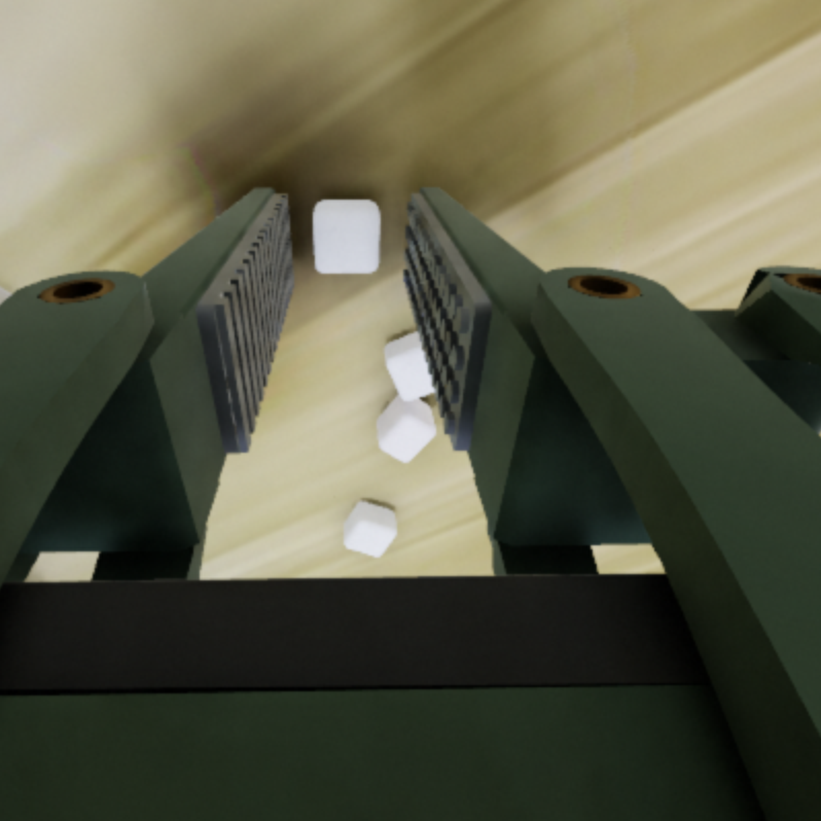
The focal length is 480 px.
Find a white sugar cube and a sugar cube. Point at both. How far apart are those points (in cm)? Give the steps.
White sugar cube: pixel (348, 247), depth ≈ 11.6 cm
Sugar cube: pixel (408, 418), depth ≈ 14.1 cm
Offset in the image plane ≈ 4.6 cm
Depth offset = 14.1 - 11.6 = 2.5 cm
Distance = sqrt(offset in the image plane^2 + depth offset^2) = sqrt(4.6^2 + 2.5^2) = 5.2 cm
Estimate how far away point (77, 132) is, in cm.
11.3
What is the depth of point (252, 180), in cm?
11.9
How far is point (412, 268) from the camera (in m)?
0.10
